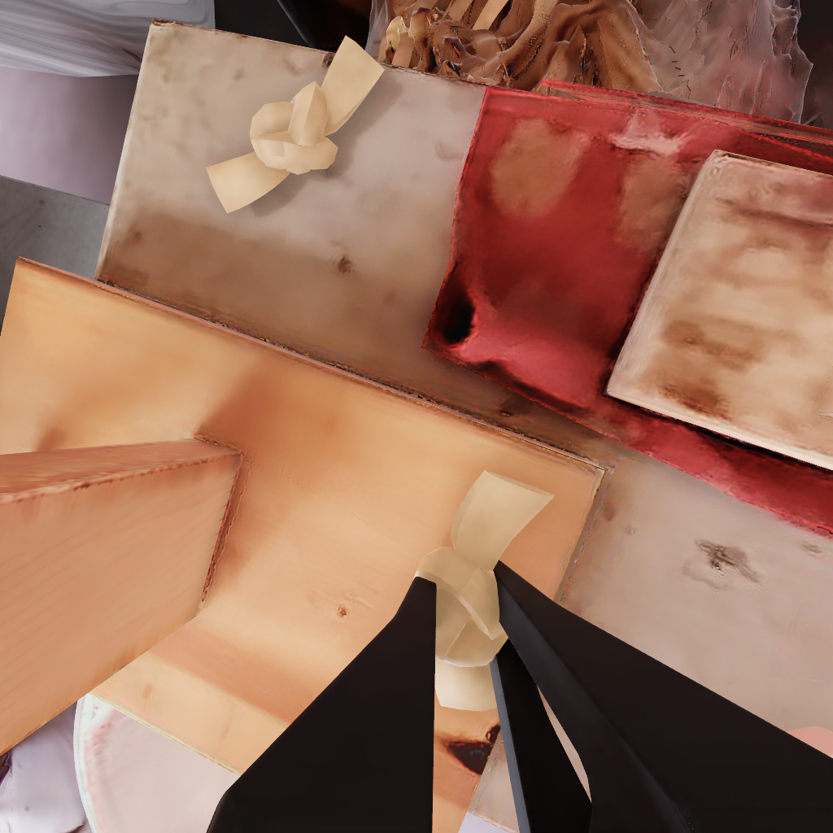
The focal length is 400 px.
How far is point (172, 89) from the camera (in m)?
0.16
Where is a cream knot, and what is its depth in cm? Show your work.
Position in the image: (285, 130)
Opposite edges: (219, 200), (379, 65)
Size in pixels = √((379 − 219)² + (200 − 65)²) = 209 px
True size ≈ 6.9 cm
Distance from the camera = focal length × true size ÷ size in pixels = 400 × 6.9 ÷ 209 = 13.2 cm
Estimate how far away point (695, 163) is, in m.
0.12
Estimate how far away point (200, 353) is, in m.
0.13
